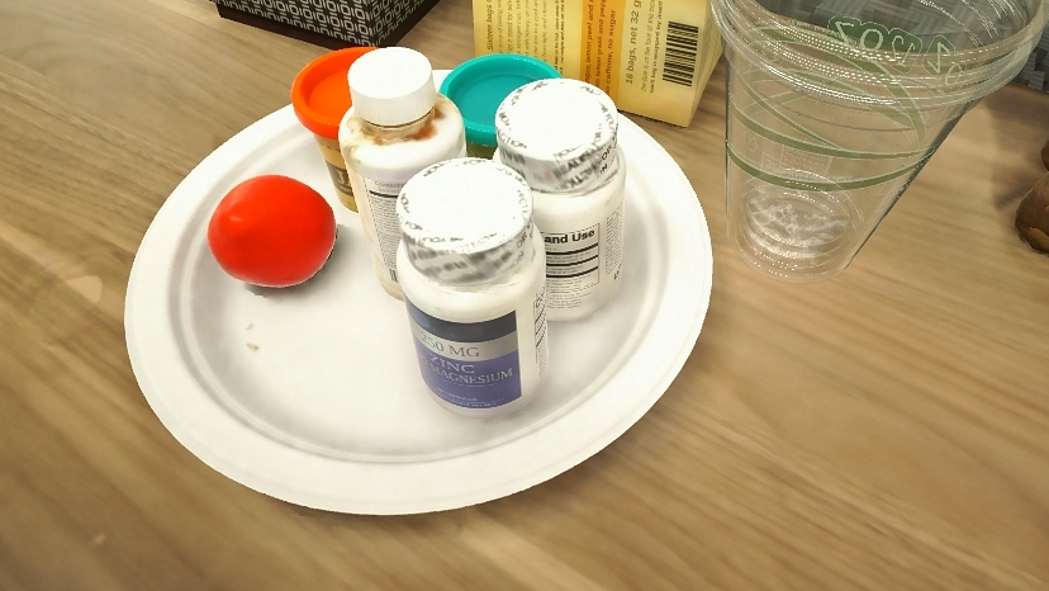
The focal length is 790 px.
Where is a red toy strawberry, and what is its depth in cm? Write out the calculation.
Location: (245, 226)
Edge pixels: (213, 213), (333, 249)
Size in pixels = √((333 − 213)² + (249 − 213)²) = 125 px
True size ≈ 4.6 cm
Distance = focal length × true size ÷ size in pixels = 790 × 4.6 ÷ 125 = 29.1 cm
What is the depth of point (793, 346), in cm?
29.6
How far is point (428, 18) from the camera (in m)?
0.443
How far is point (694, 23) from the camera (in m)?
0.335
